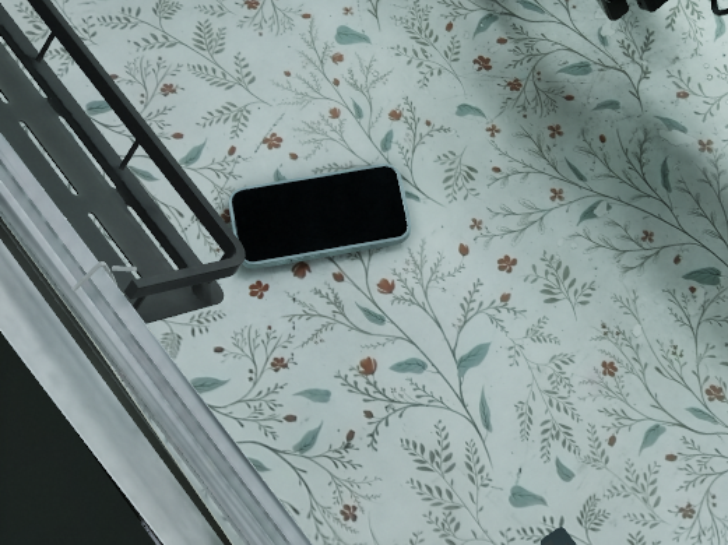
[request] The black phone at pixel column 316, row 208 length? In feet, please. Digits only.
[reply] 0.5
